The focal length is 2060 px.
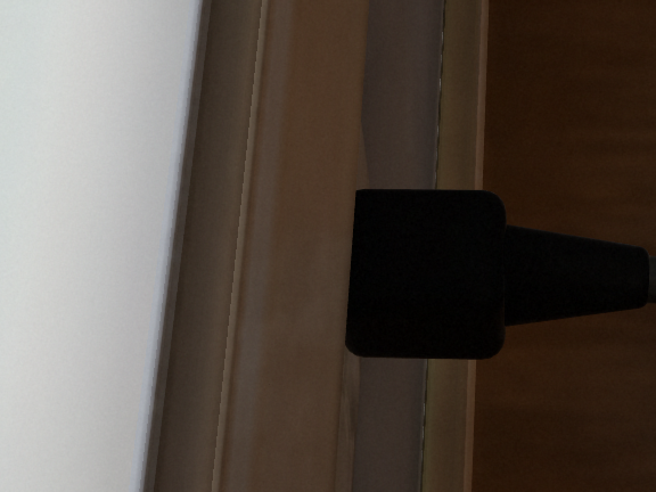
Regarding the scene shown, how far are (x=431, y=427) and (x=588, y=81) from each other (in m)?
0.195

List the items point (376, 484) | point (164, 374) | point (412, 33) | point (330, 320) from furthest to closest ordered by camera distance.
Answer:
point (412, 33) → point (376, 484) → point (330, 320) → point (164, 374)

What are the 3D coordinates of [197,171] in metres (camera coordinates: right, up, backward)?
(-0.011, 0.006, -0.174)

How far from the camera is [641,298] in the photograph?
0.342 metres

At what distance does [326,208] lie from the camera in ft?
0.756

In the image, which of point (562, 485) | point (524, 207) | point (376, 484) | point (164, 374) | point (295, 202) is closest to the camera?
point (164, 374)

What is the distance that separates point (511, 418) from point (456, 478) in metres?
0.083

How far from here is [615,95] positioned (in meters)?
0.786

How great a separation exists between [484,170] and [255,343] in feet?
1.971

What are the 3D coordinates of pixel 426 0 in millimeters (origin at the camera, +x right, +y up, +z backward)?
(31, 77, -647)

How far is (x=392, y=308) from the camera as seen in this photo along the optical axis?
1.104ft

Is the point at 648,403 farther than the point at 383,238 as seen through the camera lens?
Yes

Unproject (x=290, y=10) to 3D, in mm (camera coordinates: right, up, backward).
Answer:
(-4, 23, -199)

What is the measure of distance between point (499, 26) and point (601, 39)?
4.0cm

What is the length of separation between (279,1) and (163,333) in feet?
0.135

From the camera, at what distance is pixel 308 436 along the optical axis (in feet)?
0.710

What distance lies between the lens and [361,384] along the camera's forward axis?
0.451 meters

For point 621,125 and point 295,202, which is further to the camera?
point 621,125

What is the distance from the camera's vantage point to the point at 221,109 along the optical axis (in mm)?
177

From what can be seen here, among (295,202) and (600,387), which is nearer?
(295,202)

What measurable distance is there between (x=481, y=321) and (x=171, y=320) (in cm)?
17.5

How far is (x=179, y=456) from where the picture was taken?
0.161 meters

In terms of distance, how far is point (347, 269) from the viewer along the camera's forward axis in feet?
0.835
